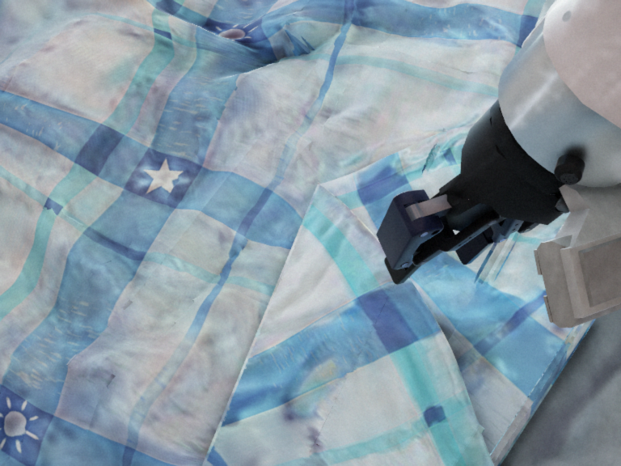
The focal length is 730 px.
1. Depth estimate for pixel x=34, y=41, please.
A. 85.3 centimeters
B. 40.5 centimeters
A
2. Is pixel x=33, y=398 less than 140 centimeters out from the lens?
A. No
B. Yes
B
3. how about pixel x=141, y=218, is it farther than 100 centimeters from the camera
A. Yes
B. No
B
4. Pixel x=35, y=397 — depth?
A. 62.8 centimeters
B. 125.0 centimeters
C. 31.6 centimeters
A
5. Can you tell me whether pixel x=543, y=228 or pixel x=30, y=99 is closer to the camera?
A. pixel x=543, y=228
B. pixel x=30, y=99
A
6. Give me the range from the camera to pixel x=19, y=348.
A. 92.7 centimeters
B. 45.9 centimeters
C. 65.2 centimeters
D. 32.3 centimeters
C
